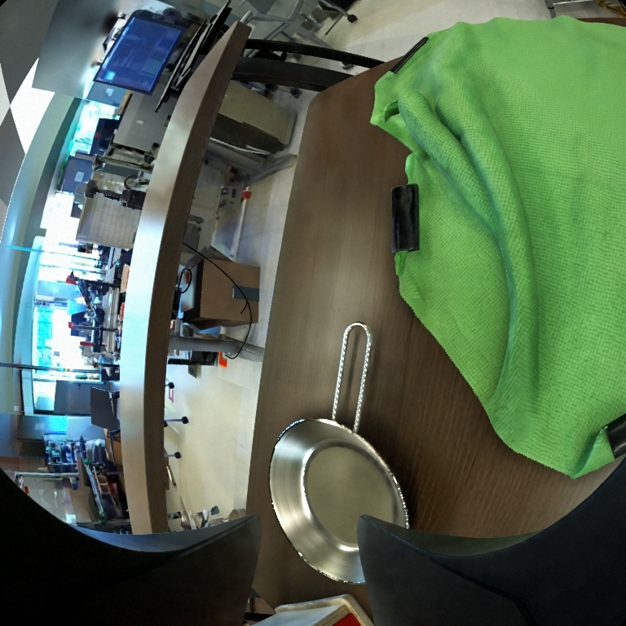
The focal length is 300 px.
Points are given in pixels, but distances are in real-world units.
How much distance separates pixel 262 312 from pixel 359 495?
4.613 feet

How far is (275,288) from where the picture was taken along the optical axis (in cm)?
29.4

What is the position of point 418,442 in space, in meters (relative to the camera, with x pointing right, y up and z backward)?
(0.066, -0.081, -0.169)

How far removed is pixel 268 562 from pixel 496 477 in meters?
0.283

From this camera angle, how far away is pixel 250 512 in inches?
11.57

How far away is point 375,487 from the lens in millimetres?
185

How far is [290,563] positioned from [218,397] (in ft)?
5.700

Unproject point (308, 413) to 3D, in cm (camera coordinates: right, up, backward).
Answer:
(-0.4, -8.4, -24.3)

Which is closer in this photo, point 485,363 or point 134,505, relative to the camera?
point 485,363

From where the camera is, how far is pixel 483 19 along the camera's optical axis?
0.700 metres

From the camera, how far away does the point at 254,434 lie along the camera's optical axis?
0.297 meters

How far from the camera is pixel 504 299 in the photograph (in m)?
0.140

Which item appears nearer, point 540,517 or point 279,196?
point 540,517

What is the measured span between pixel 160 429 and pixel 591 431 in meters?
0.259

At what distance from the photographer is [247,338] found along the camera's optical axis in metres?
1.648

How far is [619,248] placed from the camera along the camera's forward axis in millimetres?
92

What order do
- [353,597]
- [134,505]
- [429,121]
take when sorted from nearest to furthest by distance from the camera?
[429,121]
[353,597]
[134,505]
